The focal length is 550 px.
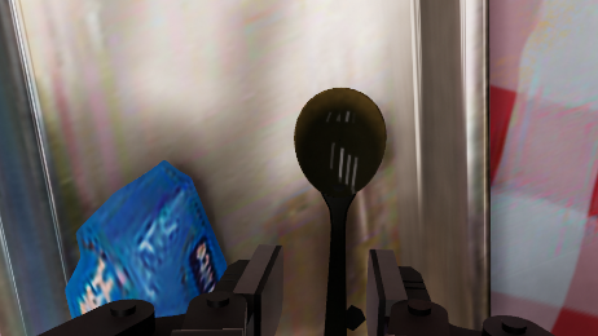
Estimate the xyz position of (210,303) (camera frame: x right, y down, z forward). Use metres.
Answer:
(-0.018, 0.028, 0.116)

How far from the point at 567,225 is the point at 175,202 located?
15.6 centimetres

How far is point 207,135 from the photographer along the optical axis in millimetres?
221

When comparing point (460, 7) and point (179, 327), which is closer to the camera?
point (179, 327)

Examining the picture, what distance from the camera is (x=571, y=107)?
209 mm

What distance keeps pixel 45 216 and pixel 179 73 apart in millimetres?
81

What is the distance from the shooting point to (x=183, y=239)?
214 mm

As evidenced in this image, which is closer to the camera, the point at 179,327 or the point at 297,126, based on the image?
the point at 179,327

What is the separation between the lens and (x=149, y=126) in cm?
22.2

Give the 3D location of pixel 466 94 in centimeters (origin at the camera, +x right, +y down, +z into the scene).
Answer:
(5.9, -2.6, 19.3)

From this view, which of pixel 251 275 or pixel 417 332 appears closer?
pixel 417 332

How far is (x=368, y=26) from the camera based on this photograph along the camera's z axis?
0.683ft

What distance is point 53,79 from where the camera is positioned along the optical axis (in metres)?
0.221

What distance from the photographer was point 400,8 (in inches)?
8.11

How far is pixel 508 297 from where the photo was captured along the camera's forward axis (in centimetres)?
22.7

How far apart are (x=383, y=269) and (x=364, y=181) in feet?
0.243

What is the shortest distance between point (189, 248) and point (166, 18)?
0.087m
